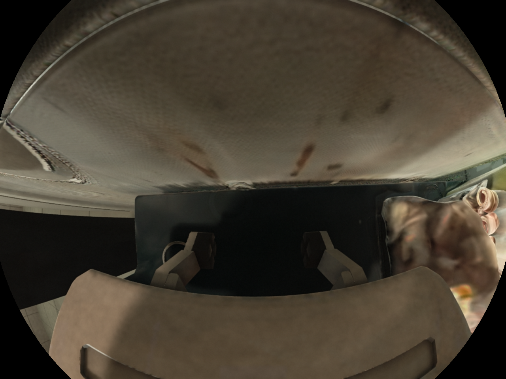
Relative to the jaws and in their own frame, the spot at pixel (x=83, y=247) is 37 cm left, 15 cm down and 7 cm forward.
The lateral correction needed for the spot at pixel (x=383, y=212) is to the right.
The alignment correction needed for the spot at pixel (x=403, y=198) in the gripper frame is 14 cm right and 1 cm up.
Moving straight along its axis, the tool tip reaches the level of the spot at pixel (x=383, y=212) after 4 cm.
